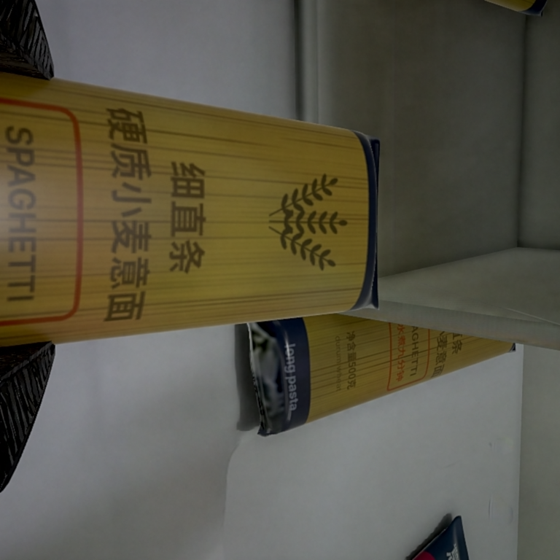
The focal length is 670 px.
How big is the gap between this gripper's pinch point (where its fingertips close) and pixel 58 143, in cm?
3.2

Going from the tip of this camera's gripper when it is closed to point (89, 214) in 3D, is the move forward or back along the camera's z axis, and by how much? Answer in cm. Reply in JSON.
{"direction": "back", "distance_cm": 1.9}

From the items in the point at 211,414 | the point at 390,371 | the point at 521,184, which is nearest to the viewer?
the point at 211,414

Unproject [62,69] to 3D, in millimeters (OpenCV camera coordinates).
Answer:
(-96, -93, 296)

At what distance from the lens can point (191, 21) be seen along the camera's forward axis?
33.8cm

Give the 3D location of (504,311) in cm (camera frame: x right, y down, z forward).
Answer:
(10.9, 1.5, 32.5)

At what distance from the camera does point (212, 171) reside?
0.21 metres

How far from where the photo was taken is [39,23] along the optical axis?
16.9 centimetres

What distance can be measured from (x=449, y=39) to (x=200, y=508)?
34.7cm

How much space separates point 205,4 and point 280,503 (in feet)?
0.96

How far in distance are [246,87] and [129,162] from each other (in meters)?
0.19

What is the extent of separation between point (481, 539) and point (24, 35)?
1.890 feet

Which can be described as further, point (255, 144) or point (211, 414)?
point (211, 414)

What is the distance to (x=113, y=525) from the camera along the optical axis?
13.31 inches

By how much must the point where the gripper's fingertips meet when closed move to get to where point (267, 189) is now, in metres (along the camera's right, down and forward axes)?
(0.064, -0.010, 0.023)

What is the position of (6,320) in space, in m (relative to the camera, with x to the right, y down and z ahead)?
(-0.070, 0.010, 0.172)

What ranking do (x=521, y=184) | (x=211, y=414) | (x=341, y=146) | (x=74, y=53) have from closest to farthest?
(x=341, y=146) < (x=74, y=53) < (x=211, y=414) < (x=521, y=184)

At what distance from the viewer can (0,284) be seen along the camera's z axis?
0.550 ft

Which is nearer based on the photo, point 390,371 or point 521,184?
point 390,371

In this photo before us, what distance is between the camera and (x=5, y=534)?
0.30m

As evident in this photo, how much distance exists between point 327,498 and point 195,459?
120 millimetres

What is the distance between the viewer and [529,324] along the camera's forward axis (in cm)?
30.5

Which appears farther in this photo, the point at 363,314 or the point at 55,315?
the point at 363,314

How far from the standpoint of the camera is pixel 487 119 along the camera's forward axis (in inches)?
20.02

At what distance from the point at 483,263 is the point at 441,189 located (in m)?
0.06

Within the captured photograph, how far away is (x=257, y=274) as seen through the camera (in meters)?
0.22

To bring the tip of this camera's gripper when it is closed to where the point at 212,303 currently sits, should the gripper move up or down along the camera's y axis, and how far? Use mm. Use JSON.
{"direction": "down", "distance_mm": 28}
